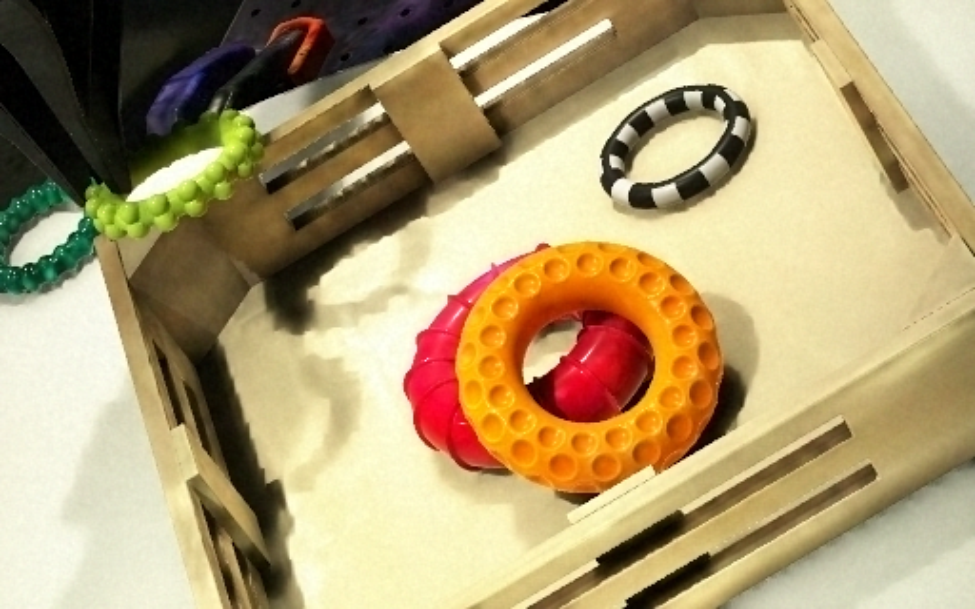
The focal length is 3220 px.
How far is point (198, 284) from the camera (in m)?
1.239
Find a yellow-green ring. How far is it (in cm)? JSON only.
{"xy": [212, 130], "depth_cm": 117.0}
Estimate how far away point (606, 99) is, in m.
1.236
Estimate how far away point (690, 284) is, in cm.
108.3
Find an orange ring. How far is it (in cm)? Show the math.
Location: (537, 438)
Edge pixels: (462, 410), (713, 321)
Apparent size = sqrt((713 - 462)^2 + (410 - 321)^2) = 266 px
Actual size ≈ 8.9 cm
Depth = focal length * actual size / apparent size = 3220 * 8.9 / 266 = 107.7 cm
